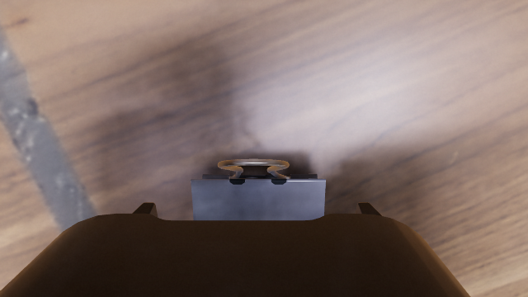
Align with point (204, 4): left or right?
Left, no doubt.
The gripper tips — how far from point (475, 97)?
roughly 0.107 metres
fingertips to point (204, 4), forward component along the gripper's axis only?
0.061 metres or so.
